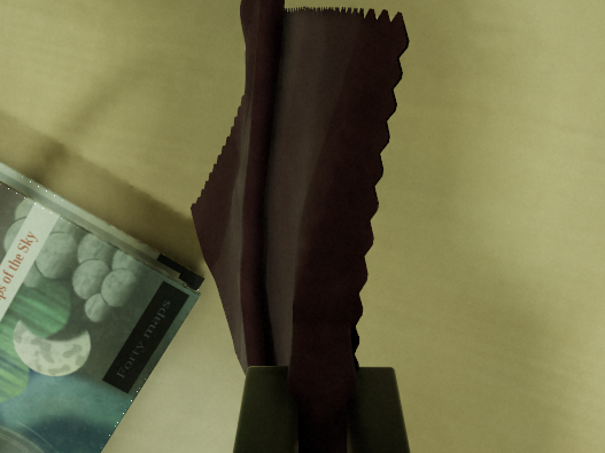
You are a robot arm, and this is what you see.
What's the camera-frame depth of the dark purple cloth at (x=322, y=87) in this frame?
13.6 cm
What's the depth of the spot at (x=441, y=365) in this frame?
39.0 cm
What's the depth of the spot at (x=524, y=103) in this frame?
35.0 cm
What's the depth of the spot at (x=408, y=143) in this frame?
35.6 cm
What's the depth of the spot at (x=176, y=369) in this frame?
39.1 cm
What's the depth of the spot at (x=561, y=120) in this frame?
35.3 cm
